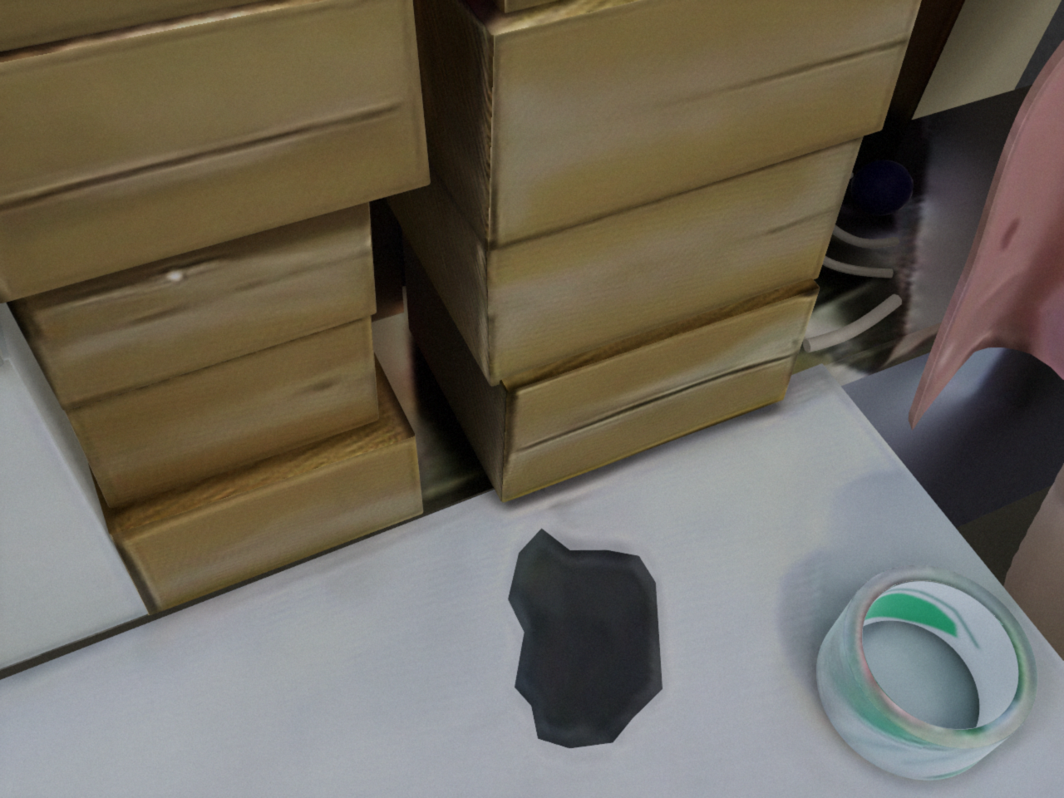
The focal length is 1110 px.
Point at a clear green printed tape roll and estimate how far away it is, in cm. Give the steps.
Position in the image: (1007, 683)
Edge pixels: (841, 736), (1004, 605)
Size in the image = √((1004 - 841)² + (736 - 605)²) = 209 px
True size ≈ 10.3 cm
Depth = focal length × true size / size in the image = 1110 × 10.3 / 209 = 54.7 cm
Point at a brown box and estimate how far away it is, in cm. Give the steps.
Position in the image: (297, 511)
Edge pixels: (113, 543), (412, 427)
Size in the image = √((412 - 113)² + (543 - 427)²) = 321 px
True size ≈ 14.4 cm
Depth = focal length × true size / size in the image = 1110 × 14.4 / 321 = 49.8 cm
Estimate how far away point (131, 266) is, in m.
0.373
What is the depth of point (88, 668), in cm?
53.7
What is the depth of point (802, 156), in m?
0.495
